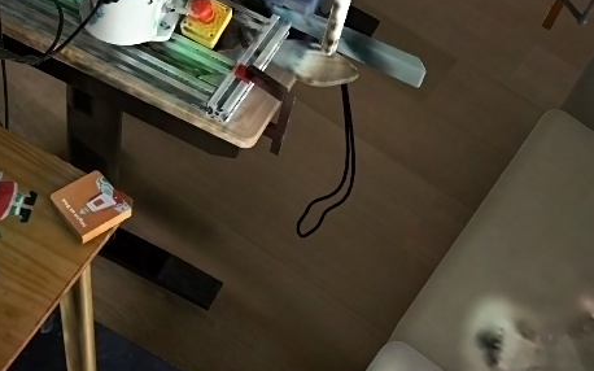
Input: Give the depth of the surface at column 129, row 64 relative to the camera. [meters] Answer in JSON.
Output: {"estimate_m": 1.65}
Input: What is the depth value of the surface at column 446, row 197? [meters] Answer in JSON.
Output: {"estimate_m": 2.52}
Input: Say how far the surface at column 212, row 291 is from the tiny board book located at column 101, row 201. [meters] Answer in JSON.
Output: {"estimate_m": 0.98}
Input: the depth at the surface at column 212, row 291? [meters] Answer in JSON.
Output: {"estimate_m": 2.16}
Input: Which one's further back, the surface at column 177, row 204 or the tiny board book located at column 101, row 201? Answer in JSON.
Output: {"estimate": "surface at column 177, row 204"}
